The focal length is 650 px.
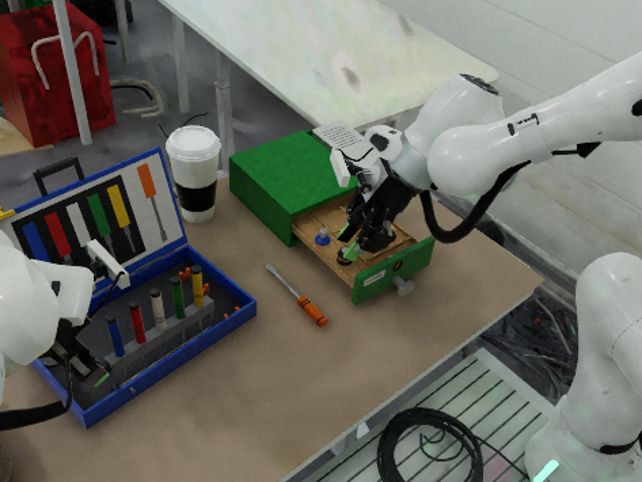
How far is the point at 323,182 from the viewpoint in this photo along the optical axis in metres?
1.232

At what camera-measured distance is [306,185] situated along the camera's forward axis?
4.007 ft

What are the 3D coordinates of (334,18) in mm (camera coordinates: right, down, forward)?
(42, -673, 1983)

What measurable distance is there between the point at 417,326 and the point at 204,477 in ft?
1.391

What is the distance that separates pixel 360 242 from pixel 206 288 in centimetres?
26.7

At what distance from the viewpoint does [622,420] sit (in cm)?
87.7

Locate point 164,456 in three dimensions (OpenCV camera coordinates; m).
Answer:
(-0.212, 0.293, 0.891)

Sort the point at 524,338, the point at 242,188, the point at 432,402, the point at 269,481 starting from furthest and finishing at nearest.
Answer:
the point at 524,338 > the point at 242,188 > the point at 432,402 > the point at 269,481

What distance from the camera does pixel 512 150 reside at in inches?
32.31

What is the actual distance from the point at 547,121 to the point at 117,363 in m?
0.647

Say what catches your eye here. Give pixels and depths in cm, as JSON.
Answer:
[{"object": "big screwdriver", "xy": [319, 319], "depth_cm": 107.1}, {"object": "white coffee cup", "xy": [189, 186], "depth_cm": 117.8}]

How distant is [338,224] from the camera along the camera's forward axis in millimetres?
1207

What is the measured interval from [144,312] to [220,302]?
4.81 inches

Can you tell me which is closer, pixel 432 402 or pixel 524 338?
pixel 432 402

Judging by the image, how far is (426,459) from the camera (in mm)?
1066

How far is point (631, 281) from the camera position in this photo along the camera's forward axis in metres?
0.836

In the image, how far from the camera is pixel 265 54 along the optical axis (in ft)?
5.819

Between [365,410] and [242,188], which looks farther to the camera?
[242,188]
